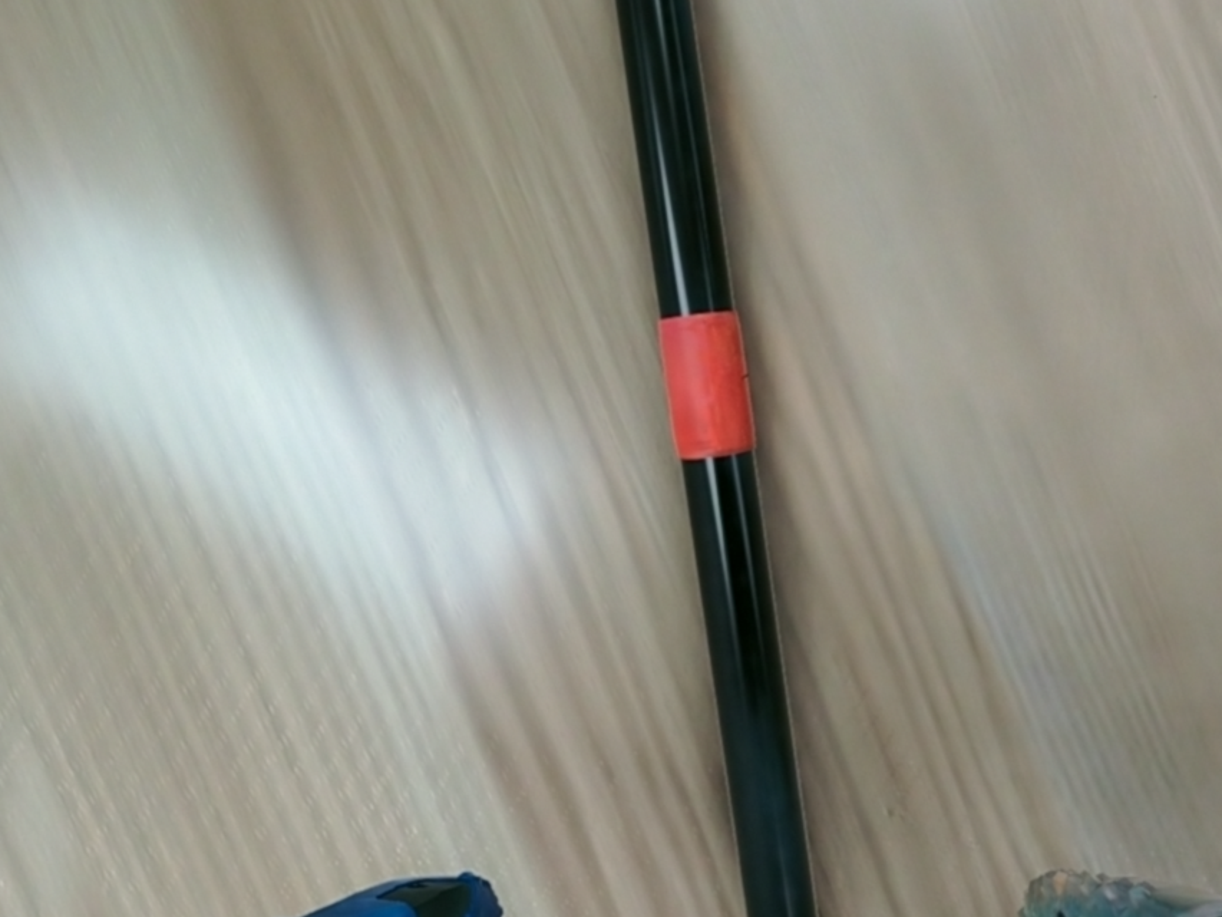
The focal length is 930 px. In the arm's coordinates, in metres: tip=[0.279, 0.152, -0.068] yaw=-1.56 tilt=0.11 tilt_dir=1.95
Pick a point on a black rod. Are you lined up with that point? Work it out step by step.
Black rod: at (730, 504)
Spot straight below the gripper: (749, 822)
Error right in the picture: about -0.003 m
Error up in the picture: about 0.049 m
Picture right, in the arm's axes = (cos(yaw), sin(yaw)) = (cos(-1.56), sin(-1.56)) = (0.011, -1.000)
Picture up, in the arm's axes = (-sin(yaw), cos(yaw)) = (1.000, 0.011)
Move = error right * picture right + error up * picture up = -0.003 * (0.011, -1.000) + 0.049 * (1.000, 0.011) = (0.049, 0.004) m
Target = tip + move = (0.279, 0.152) + (0.049, 0.004) = (0.328, 0.156) m
Distance to move = sqrt(0.049^2 + 0.004^2) = 0.049 m
Lined up (within 0.02 m)? 0.049 >= 0.02, so no
